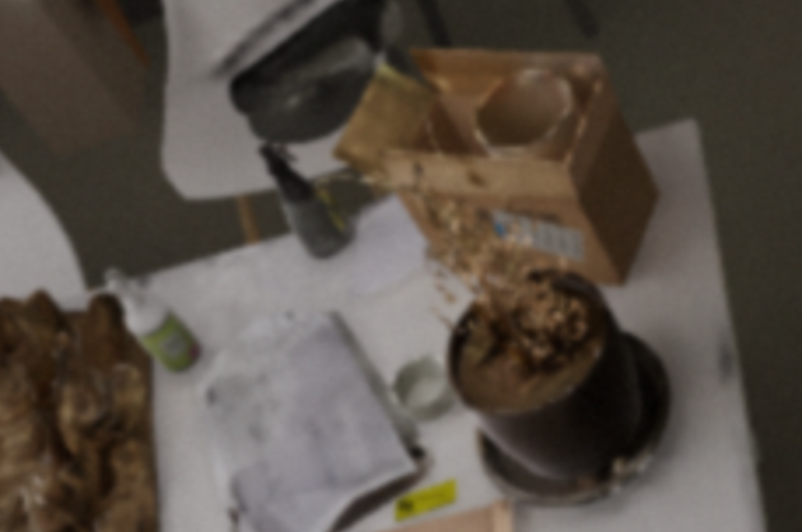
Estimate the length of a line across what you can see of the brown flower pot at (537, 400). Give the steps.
Real span ≈ 19.6 cm
Edges: (445, 350), (578, 276)
Span in the image = √((578 - 445)² + (350 - 276)²) = 152 px
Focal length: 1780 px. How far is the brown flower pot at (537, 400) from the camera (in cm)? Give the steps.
Distance from the camera = focal length · real span / span in the image = 1780 · 19.6 / 152 = 229.5 cm
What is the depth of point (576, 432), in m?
2.243
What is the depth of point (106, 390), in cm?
254.7
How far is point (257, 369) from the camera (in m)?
2.616
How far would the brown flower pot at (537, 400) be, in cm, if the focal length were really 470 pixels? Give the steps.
Distance from the camera = focal length · real span / span in the image = 470 · 19.6 / 152 = 60.6 cm
